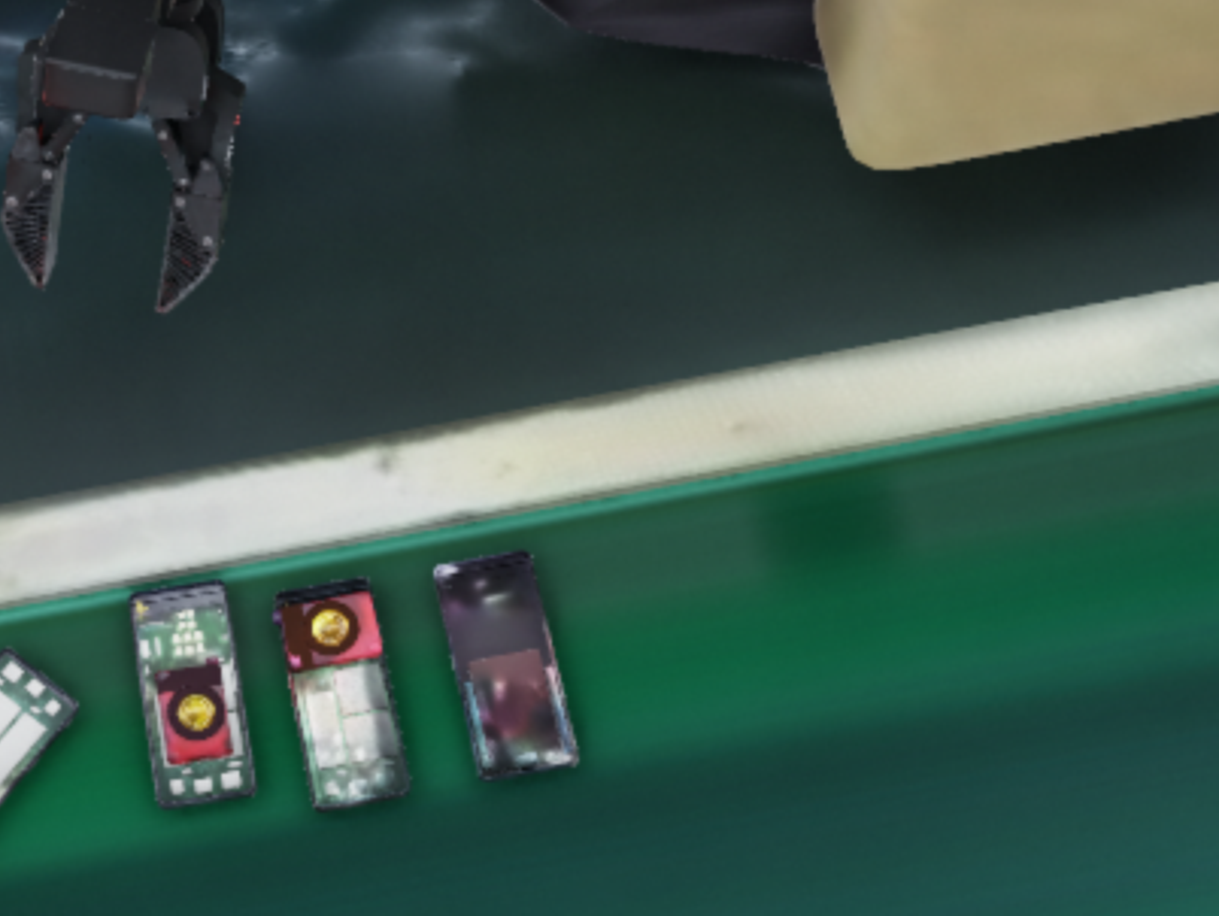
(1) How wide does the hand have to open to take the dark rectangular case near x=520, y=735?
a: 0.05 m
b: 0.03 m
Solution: a
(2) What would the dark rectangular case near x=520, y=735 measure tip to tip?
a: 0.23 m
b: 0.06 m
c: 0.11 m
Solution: c
